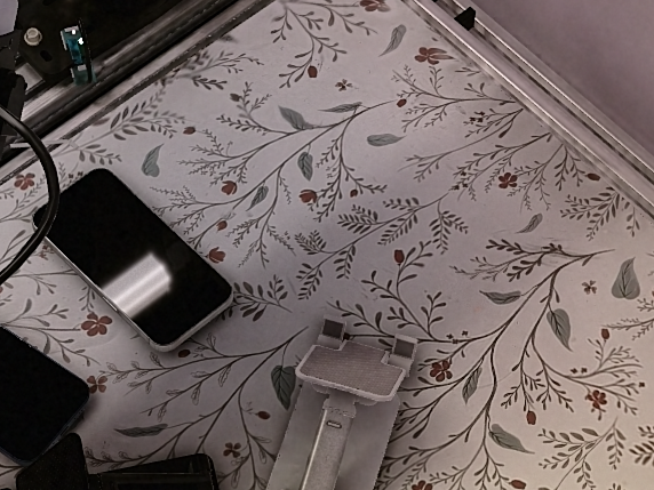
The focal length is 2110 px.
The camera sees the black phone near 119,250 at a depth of 1.46 metres.
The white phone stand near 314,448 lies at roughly 1.35 metres from the camera.
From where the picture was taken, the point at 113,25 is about 1.56 metres away.
